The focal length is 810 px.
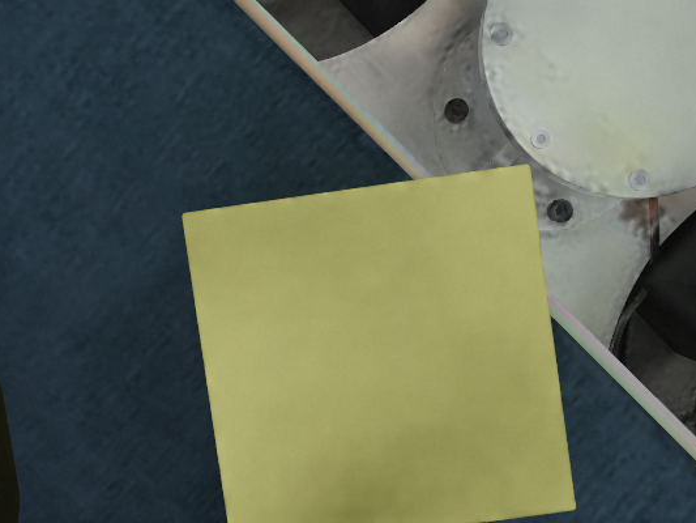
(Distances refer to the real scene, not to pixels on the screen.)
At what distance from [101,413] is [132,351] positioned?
0.02 meters

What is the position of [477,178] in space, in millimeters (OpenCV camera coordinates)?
(25, -16, 158)

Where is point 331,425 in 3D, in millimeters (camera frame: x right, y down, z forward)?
(-3, 33, 161)

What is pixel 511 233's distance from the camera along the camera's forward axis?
158mm

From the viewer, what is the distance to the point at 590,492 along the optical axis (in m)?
0.23

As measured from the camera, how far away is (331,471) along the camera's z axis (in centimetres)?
16.2

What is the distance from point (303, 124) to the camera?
0.23m

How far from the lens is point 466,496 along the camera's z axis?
16.1cm

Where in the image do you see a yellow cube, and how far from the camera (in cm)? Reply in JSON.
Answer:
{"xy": [411, 378], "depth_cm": 16.0}

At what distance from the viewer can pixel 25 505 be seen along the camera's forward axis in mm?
236

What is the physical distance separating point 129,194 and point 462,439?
4.88 inches

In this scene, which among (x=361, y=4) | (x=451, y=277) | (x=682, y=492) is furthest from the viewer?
(x=361, y=4)

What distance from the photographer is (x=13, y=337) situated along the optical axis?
0.770 feet

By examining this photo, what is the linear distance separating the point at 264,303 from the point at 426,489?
0.05m

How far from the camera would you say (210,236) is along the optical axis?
161 mm

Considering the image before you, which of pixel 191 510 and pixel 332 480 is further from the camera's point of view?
pixel 191 510

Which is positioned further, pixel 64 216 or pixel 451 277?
pixel 64 216

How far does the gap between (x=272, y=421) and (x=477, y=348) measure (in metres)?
0.04
